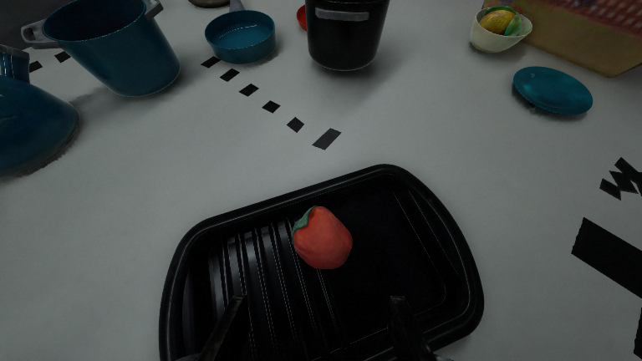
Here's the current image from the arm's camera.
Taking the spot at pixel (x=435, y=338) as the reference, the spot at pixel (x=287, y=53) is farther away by 19.5 cm.
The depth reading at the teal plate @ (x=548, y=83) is 29.6 cm.
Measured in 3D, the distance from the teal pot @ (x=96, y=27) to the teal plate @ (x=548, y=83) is 66.4 cm.
